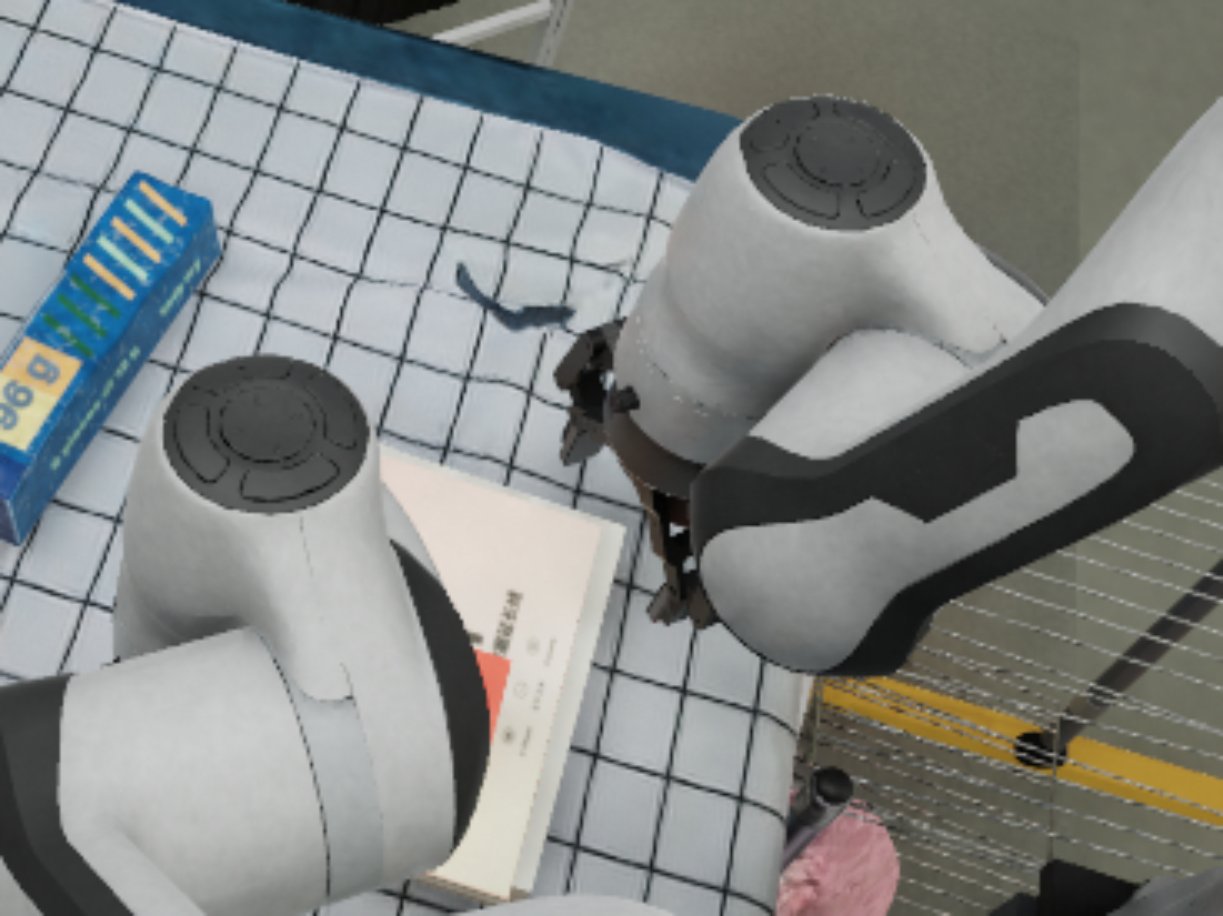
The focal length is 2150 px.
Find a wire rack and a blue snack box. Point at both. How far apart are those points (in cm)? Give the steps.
Wire rack: pixel (821, 797), depth ≈ 122.0 cm
Blue snack box: pixel (118, 264), depth ≈ 113.0 cm
Offset in the image plane ≈ 49.2 cm
Depth offset = 122.0 - 113.0 = 9.0 cm
Distance = sqrt(offset in the image plane^2 + depth offset^2) = sqrt(49.2^2 + 9.0^2) = 50.0 cm
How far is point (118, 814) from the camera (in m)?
0.655
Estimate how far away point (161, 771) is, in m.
0.671
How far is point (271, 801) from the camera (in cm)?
67.8
